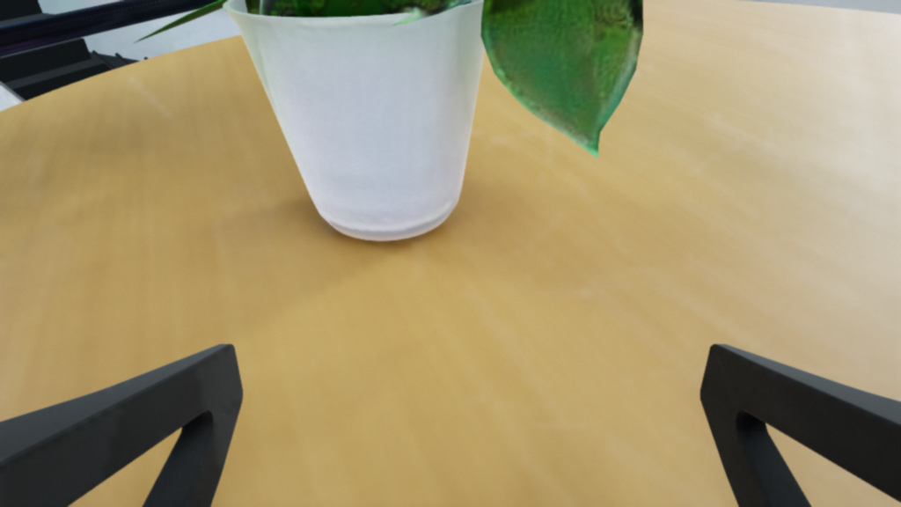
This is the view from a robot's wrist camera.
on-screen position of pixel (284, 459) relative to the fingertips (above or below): below
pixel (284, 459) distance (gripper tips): 85mm
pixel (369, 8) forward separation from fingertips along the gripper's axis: 117mm
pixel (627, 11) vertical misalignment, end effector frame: up by 67mm
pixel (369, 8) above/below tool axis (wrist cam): up by 68mm
